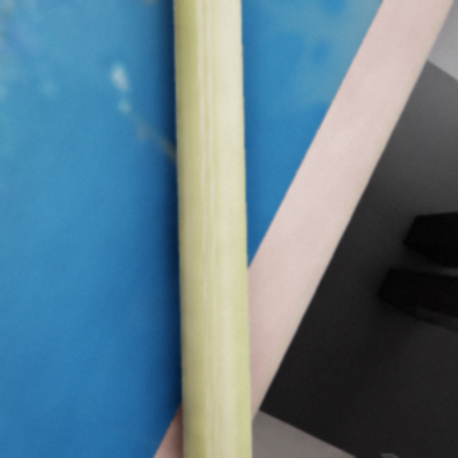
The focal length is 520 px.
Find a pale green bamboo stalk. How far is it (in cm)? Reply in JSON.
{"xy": [224, 367], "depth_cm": 15.7}
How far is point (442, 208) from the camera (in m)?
0.842
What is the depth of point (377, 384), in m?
0.812
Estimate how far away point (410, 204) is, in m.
0.830
